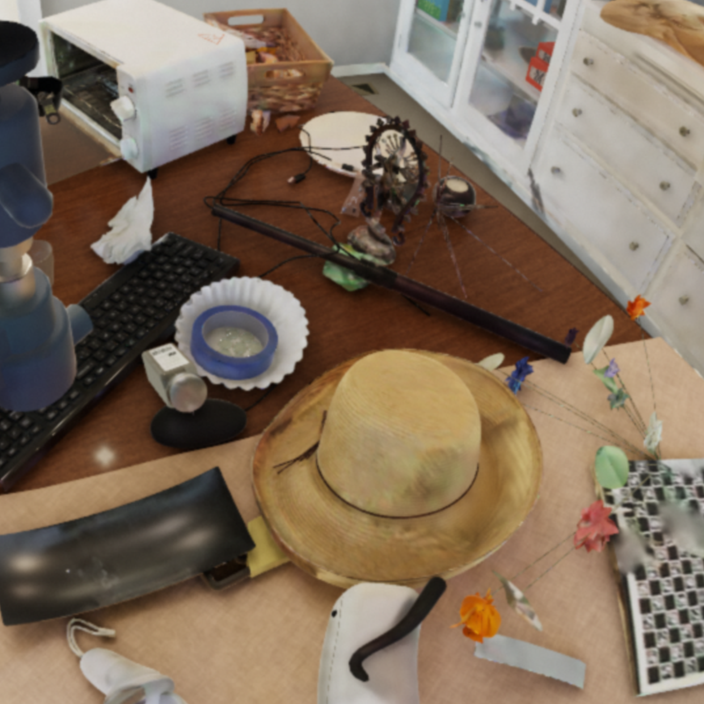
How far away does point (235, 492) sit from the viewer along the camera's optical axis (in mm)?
699

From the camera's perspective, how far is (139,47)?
95.0 cm

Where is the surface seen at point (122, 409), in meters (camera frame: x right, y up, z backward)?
(-0.271, -0.072, -0.746)

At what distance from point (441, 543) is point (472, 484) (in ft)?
0.22

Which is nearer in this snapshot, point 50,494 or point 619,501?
point 50,494

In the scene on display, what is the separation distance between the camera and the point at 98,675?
1.653 feet

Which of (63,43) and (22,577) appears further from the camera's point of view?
(63,43)

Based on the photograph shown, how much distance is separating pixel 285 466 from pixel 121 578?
0.21 meters

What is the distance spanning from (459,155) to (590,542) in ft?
7.45

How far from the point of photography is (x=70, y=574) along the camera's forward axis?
0.58 meters

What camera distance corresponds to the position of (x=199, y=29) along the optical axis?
101.9 cm

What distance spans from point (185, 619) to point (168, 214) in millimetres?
637

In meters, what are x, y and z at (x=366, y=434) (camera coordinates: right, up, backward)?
(0.014, -0.077, -0.609)

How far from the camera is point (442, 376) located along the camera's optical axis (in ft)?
2.21

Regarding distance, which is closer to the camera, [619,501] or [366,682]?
[366,682]

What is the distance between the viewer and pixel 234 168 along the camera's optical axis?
3.587 feet

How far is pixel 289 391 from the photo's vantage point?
803mm
